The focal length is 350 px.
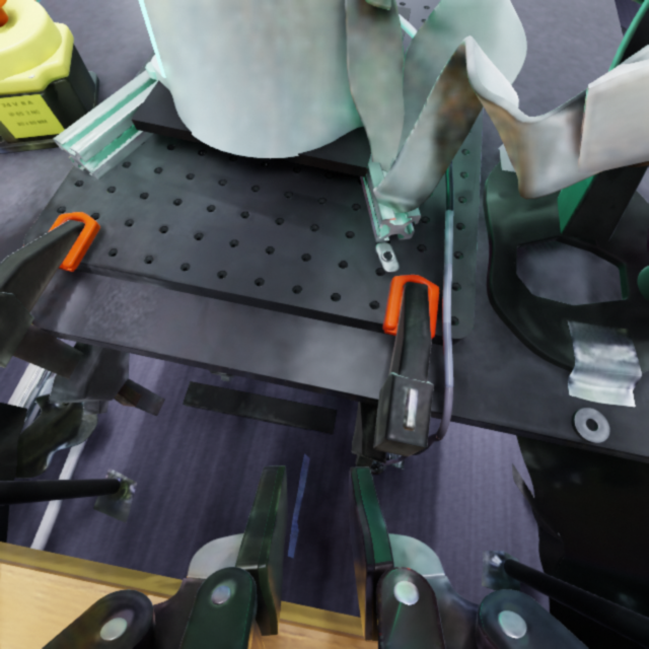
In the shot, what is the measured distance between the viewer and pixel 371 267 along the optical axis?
233 mm

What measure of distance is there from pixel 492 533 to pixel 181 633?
109.7cm

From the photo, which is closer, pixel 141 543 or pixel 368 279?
pixel 368 279

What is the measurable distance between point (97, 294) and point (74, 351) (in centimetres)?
5.2

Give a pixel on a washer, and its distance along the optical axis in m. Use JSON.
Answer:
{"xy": [599, 433], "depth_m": 0.202}

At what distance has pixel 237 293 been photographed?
22.2 centimetres

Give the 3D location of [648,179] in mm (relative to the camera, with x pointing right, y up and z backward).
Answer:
(270, 120, -288)

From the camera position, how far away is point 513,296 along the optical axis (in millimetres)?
233

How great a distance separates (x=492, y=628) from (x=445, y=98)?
19.9 centimetres

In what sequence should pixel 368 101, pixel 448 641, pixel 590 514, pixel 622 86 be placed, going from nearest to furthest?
pixel 448 641 → pixel 622 86 → pixel 368 101 → pixel 590 514

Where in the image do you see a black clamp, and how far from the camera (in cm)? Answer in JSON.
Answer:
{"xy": [32, 269], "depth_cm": 19.9}

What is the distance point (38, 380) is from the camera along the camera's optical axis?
0.974 m

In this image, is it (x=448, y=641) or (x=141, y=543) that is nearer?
(x=448, y=641)

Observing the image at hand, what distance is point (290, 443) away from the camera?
3.274 feet

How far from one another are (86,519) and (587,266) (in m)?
1.186

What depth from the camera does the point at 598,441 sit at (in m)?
0.200

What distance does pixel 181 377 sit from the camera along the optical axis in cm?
106.6

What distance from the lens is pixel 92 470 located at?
95.7 cm

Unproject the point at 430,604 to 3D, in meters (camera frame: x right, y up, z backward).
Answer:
(0.020, -0.054, -0.067)
